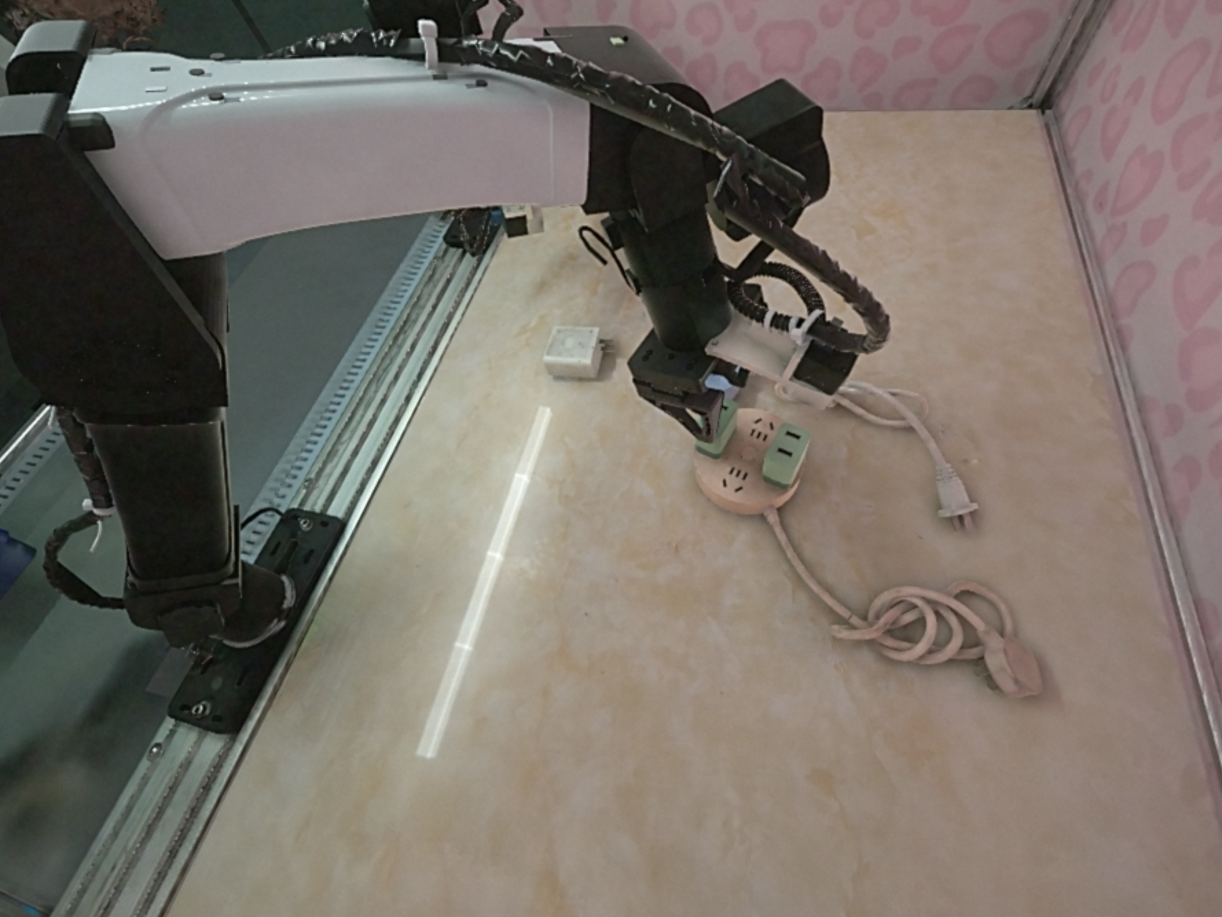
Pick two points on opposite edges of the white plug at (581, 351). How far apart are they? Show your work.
Real size ~ 6.3 cm
Edge pixels: (545, 350), (602, 353)
Size in the image = sqrt((602 - 545)**2 + (353 - 350)**2) = 57 px
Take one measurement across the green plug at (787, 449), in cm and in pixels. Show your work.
Real size ~ 5.8 cm
Edge pixels: (772, 485), (798, 426)
Size in the image = sqrt((798 - 772)**2 + (485 - 426)**2) = 64 px
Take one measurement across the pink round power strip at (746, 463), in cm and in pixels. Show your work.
Real size ~ 10.3 cm
Edge pixels: (724, 508), (771, 414)
Size in the image = sqrt((771 - 724)**2 + (508 - 414)**2) = 105 px
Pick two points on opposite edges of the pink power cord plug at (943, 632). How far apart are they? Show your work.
Real size ~ 6.8 cm
Edge pixels: (934, 663), (961, 581)
Size in the image = sqrt((961 - 934)**2 + (663 - 581)**2) = 86 px
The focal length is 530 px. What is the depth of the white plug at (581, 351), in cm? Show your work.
Distance from the camera = focal length * real size / size in the image = 530 * 6.3 / 57 = 58.6 cm
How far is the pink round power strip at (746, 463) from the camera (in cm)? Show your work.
Distance from the camera = focal length * real size / size in the image = 530 * 10.3 / 105 = 52.0 cm
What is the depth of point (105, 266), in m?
0.19
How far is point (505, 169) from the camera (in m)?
0.23
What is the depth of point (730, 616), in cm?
44.6
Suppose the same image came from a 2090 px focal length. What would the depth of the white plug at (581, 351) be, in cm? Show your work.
Distance from the camera = focal length * real size / size in the image = 2090 * 6.3 / 57 = 231.0 cm
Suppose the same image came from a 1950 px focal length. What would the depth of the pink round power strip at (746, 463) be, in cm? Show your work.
Distance from the camera = focal length * real size / size in the image = 1950 * 10.3 / 105 = 191.3 cm
